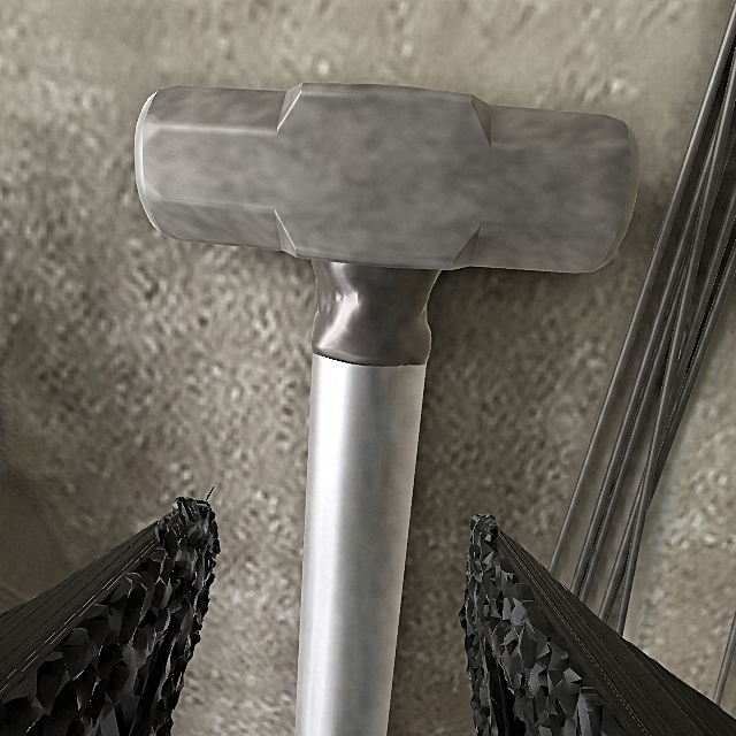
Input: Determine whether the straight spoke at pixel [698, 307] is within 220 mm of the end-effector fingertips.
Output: yes
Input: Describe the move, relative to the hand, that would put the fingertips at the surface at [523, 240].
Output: It needs 31 mm right, 47 mm up and 22 mm forward.
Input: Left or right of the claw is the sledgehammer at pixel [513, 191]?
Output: I'd say right.
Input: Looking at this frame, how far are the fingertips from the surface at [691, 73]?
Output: Estimated at 114 mm.
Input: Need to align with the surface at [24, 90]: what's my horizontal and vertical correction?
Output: Just 70 mm left and 70 mm up.
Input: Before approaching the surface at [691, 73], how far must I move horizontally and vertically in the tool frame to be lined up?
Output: In gripper coordinates, pointing the fingers straight at the surface at [691, 73] calls for a shift of 68 mm right and 74 mm up.
